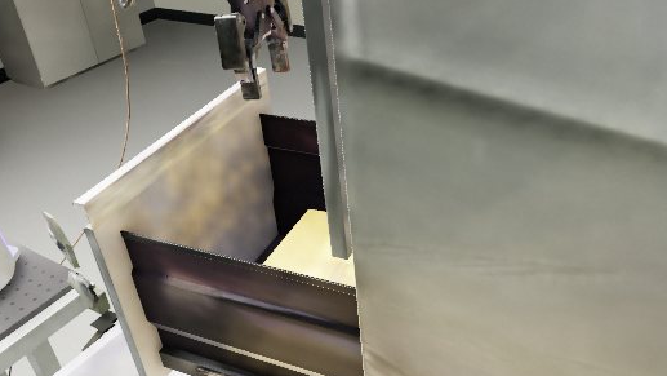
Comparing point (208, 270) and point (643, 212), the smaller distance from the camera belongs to point (643, 212).
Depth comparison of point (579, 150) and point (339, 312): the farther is point (339, 312).
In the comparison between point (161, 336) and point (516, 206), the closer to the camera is point (516, 206).
